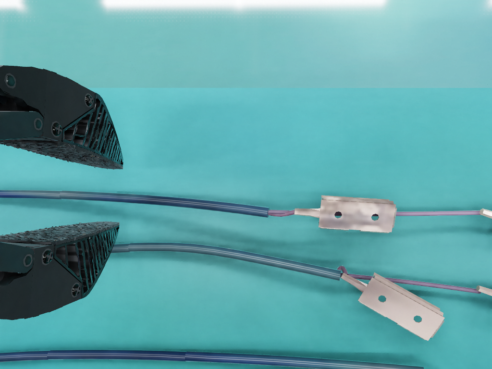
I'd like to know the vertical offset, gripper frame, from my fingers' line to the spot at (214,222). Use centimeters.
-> Down: 1.6 cm
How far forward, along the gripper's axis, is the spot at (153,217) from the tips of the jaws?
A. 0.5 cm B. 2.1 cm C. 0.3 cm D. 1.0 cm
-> B. 2.1 cm
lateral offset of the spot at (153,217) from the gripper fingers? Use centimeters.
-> Right: 1.5 cm
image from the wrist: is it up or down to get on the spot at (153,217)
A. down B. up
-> A. down
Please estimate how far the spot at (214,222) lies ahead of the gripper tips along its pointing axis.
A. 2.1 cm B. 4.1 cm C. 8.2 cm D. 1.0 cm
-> A. 2.1 cm
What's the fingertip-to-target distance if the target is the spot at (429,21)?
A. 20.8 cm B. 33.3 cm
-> A. 20.8 cm
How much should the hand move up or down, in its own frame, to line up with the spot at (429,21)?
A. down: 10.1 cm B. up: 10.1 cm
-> B. up: 10.1 cm
